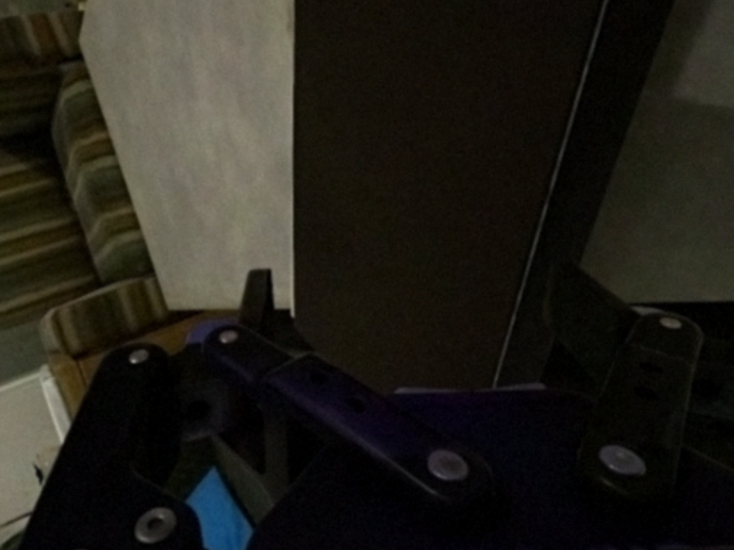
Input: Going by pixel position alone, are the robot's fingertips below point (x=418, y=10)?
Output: yes
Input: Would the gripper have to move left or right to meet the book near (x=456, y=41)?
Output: right
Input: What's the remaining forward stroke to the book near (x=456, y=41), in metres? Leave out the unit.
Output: 0.023
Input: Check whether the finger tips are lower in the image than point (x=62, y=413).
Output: no
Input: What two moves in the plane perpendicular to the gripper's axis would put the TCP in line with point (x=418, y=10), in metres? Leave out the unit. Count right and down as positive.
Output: (0.008, -0.085)
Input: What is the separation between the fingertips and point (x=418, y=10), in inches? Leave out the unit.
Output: 3.7
